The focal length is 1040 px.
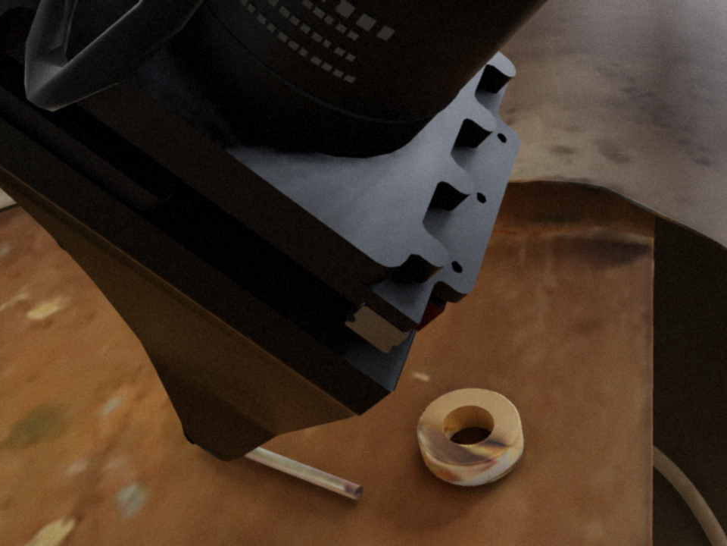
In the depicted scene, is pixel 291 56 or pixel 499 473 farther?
pixel 499 473

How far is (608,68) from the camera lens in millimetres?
408

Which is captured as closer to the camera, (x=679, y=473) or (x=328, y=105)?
(x=328, y=105)

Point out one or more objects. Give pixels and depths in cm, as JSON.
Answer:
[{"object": "thin metal rod", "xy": [285, 467], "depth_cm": 28.5}, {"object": "cord", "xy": [707, 522], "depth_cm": 33.4}]

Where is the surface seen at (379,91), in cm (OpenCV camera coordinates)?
(0.2, -2.7, 15.5)

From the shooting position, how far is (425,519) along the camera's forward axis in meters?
0.269

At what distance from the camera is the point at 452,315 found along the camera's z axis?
1.070ft

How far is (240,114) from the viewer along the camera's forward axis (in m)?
0.160

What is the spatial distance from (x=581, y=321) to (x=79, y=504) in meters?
0.156

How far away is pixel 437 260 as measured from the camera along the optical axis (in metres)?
0.168

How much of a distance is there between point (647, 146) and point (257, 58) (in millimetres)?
244

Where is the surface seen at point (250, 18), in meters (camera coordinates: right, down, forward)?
(-0.016, -0.036, 0.149)

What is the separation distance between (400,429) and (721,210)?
13.5 cm

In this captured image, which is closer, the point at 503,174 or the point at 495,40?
the point at 495,40

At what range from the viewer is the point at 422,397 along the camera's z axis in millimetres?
301

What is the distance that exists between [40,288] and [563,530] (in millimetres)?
212

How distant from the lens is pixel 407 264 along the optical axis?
0.168 meters

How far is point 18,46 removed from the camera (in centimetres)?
15.3
